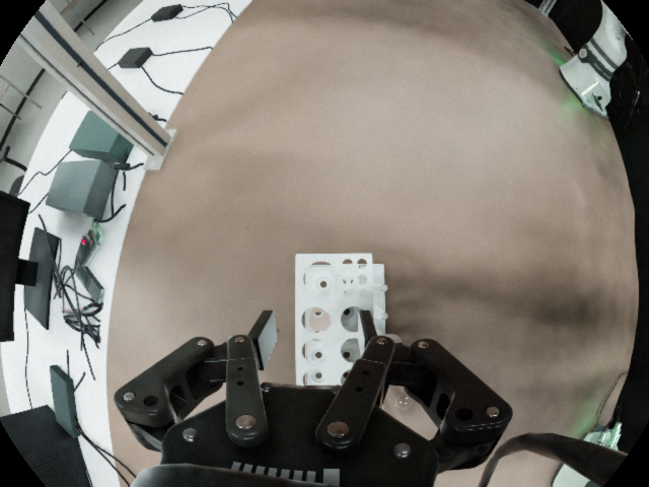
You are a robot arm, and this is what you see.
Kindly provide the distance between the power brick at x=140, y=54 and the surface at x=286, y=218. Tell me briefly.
approx 63.4 cm
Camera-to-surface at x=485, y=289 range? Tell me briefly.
Approximately 31.3 cm.
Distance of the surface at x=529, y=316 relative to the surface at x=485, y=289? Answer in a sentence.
My estimate is 10.7 cm.
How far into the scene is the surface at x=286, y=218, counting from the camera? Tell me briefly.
Estimated at 33.9 cm.
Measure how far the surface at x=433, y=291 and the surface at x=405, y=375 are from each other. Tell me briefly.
Straight line: 24.1 cm.
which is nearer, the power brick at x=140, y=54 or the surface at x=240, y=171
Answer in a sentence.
The surface at x=240, y=171 is closer to the camera.
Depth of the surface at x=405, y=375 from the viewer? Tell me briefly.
Approximately 10.1 cm.
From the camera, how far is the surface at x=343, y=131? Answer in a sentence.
The depth is 36.3 cm.
